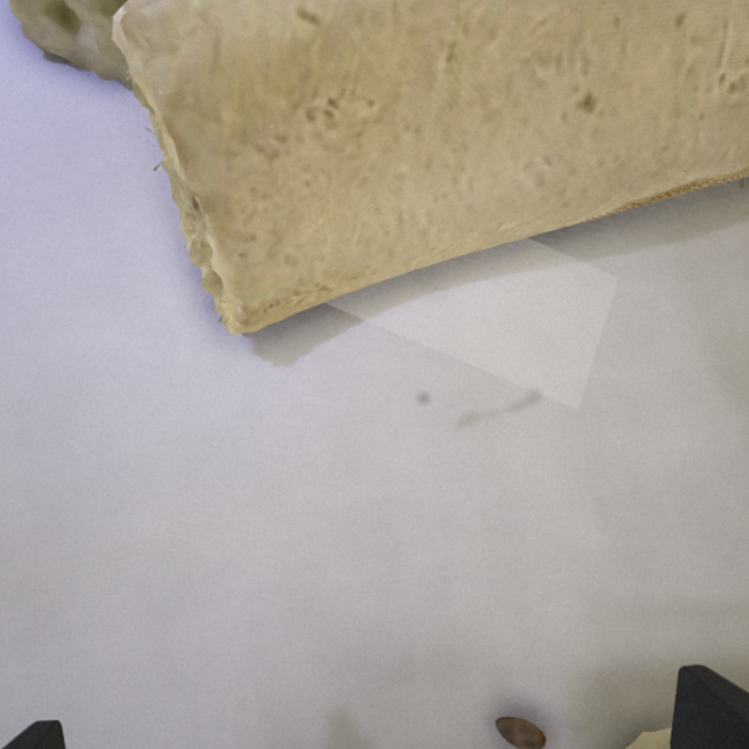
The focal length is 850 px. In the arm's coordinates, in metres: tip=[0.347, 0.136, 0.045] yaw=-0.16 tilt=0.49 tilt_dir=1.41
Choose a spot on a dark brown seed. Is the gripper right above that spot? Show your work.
Dark brown seed: at (526, 731)
Where the gripper would land: (362, 591)
Error right in the picture ~ 0.038 m
Error up in the picture ~ -0.033 m
Picture right, in the arm's axes = (cos(yaw), sin(yaw)) = (cos(-0.16), sin(-0.16)) = (0.987, -0.159)
Picture up, in the arm's axes = (-sin(yaw), cos(yaw)) = (0.159, 0.987)
Move = error right * picture right + error up * picture up = 0.038 * (0.987, -0.159) + (-0.033) * (0.159, 0.987) = (0.032, -0.039) m
New position = tip + move = (0.347, 0.136) + (0.032, -0.039) = (0.379, 0.097) m
Length of the move = sqrt(0.032**2 + (-0.039)**2) = 0.050 m
Lined up (within 0.02 m)? 0.050 >= 0.02, so no
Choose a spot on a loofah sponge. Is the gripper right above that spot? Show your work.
Loofah sponge: at (329, 144)
Where the gripper would land: (362, 591)
Error right in the picture ~ -0.004 m
Error up in the picture ~ 0.099 m
Picture right, in the arm's axes = (cos(yaw), sin(yaw)) = (cos(-0.16), sin(-0.16)) = (0.987, -0.159)
Picture up, in the arm's axes = (-sin(yaw), cos(yaw)) = (0.159, 0.987)
Move = error right * picture right + error up * picture up = -0.004 * (0.987, -0.159) + 0.099 * (0.159, 0.987) = (0.012, 0.098) m
New position = tip + move = (0.347, 0.136) + (0.012, 0.098) = (0.359, 0.234) m
Length of the move = sqrt(0.012**2 + 0.098**2) = 0.099 m
Lined up (within 0.02 m)? 0.099 >= 0.02, so no
